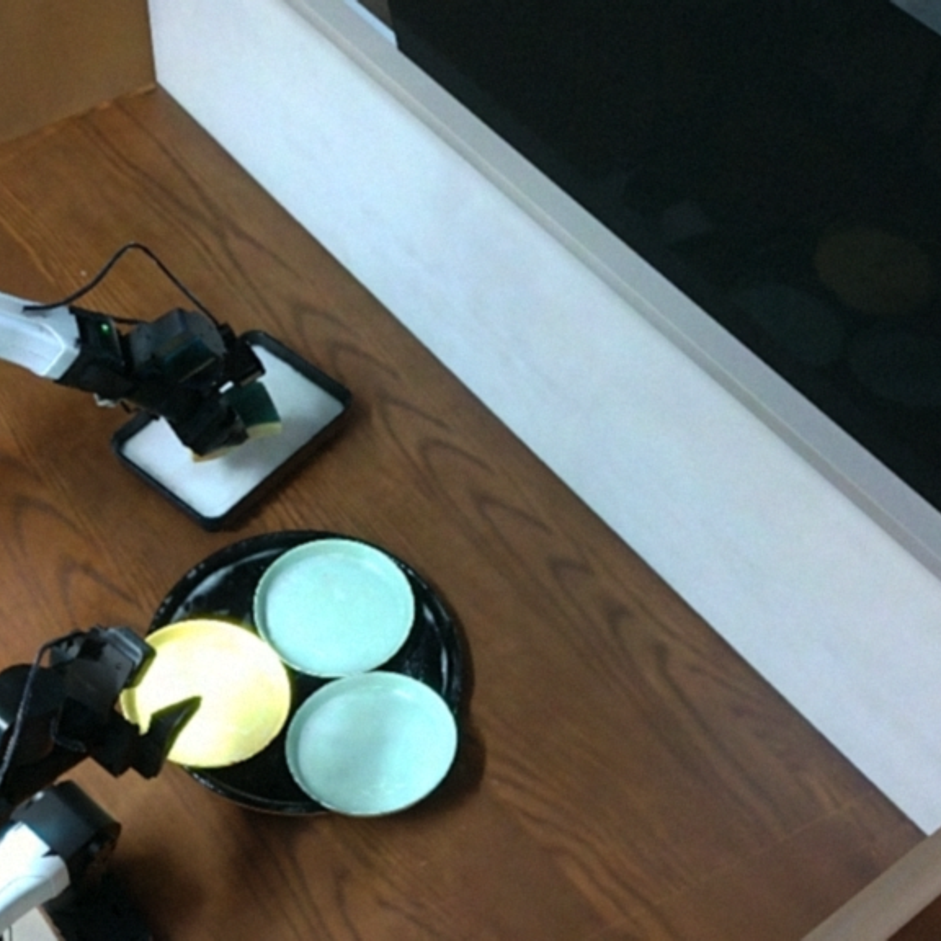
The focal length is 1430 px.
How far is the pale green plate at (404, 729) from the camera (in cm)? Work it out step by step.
Physical size ≈ 18.5 cm
Opposite edges: (286, 744), (455, 744)
Apparent size = 455 − 286 = 169 px
Distance from the camera = focal length × physical size / apparent size = 1430 × 18.5 / 169 = 156.5 cm
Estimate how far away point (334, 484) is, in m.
1.795
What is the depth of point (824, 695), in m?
1.605
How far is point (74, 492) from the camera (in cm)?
175.3
